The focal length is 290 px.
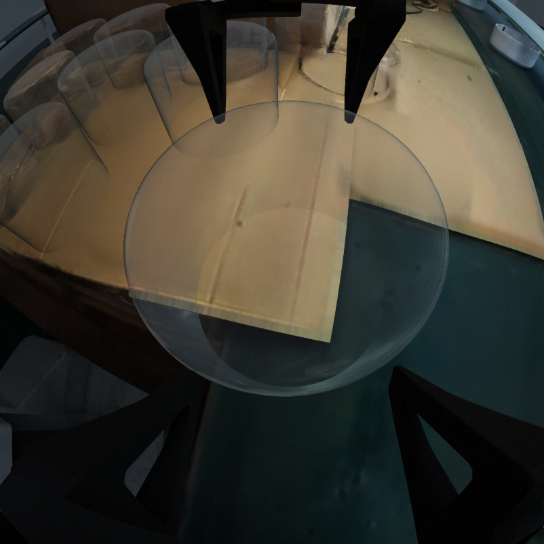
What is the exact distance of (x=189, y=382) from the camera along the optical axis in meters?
0.103

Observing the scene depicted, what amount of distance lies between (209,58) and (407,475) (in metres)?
0.212

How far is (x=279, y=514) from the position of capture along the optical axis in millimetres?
207

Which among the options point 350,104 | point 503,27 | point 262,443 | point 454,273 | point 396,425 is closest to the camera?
point 396,425

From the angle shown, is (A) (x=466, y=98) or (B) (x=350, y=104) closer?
(B) (x=350, y=104)

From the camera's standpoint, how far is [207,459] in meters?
0.232

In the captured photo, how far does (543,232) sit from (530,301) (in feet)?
0.376

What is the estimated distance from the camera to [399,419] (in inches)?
3.65

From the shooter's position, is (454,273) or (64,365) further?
(64,365)

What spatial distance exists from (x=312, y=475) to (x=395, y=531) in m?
0.109

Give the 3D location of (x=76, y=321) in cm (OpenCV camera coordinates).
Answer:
(-32.6, 8.5, 40.9)

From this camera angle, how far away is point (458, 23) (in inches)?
22.63

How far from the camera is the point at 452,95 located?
1.290 feet

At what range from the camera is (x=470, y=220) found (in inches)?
11.64

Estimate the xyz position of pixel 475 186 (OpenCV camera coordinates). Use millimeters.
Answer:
(272, -112, 314)

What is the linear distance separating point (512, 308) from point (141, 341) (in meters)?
0.490

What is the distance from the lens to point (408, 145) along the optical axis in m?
0.345
